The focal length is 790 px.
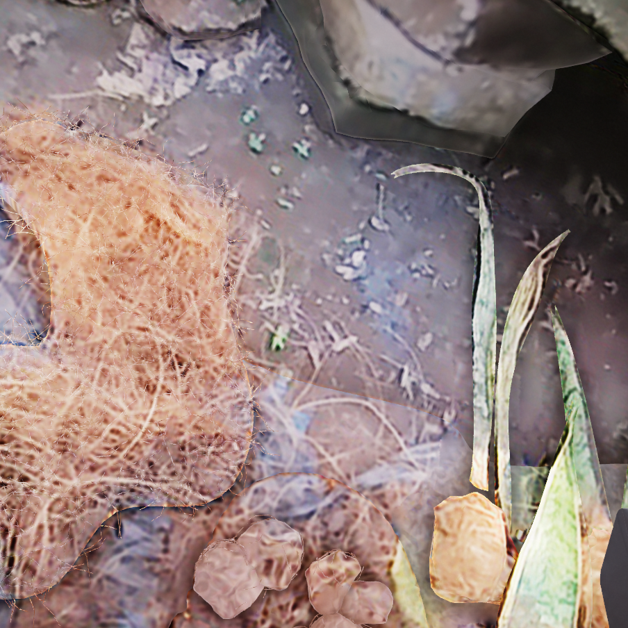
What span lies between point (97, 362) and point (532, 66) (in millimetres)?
302

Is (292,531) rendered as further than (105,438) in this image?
Yes

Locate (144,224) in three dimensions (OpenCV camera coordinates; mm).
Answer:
(-103, -54, 477)

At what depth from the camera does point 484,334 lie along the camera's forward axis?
576 millimetres

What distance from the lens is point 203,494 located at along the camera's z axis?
1.550ft

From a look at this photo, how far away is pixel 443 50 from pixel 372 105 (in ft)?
0.386

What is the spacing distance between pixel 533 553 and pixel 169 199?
0.314 m

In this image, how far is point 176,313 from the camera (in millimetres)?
471

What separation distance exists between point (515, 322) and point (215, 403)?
22.2 centimetres

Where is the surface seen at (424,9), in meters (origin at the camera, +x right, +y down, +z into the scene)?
(0.065, -0.180, 0.463)

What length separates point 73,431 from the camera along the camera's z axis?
0.425 metres

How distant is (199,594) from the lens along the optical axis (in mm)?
443

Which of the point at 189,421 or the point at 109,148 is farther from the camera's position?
the point at 109,148

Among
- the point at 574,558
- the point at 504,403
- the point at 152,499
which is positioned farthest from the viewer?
the point at 504,403

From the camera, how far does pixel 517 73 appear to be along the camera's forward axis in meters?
0.489

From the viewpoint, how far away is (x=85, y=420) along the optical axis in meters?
0.422

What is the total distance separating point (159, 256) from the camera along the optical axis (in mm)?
475
